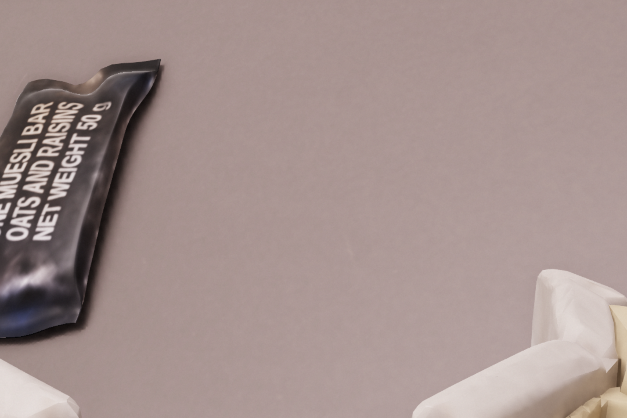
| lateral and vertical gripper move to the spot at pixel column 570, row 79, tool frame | 10 cm right and 3 cm up |
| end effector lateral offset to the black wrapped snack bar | 7 cm left |
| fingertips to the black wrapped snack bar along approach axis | 14 cm |
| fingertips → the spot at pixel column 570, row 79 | 15 cm |
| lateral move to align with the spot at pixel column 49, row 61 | 9 cm left |
